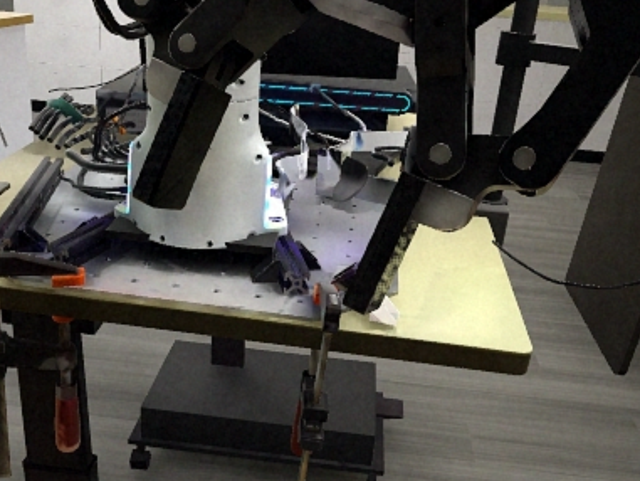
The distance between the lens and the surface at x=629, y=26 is 169 millimetres.
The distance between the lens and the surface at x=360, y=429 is 1744 millimetres.
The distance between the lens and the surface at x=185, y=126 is 201 millimetres.
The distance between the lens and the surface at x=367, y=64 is 1116 millimetres.
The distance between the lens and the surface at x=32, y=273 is 667 millimetres.
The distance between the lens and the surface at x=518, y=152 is 174 millimetres.
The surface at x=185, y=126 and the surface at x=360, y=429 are 1622 millimetres apart.
